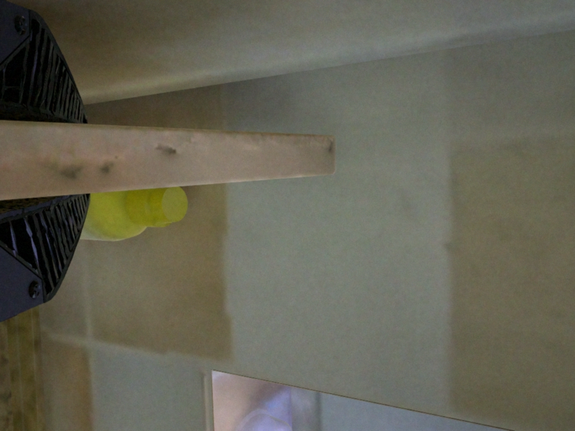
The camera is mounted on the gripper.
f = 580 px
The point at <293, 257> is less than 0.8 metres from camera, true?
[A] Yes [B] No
[A] Yes
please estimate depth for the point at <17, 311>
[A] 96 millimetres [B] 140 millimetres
[B] 140 millimetres
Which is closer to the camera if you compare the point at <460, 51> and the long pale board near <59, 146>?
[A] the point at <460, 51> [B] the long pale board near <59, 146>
[B] the long pale board near <59, 146>
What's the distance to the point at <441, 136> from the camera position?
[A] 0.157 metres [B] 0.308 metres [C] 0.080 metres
[B] 0.308 metres
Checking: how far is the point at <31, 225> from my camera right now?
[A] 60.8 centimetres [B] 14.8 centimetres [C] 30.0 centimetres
[B] 14.8 centimetres
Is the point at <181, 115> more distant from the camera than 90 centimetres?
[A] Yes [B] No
[B] No
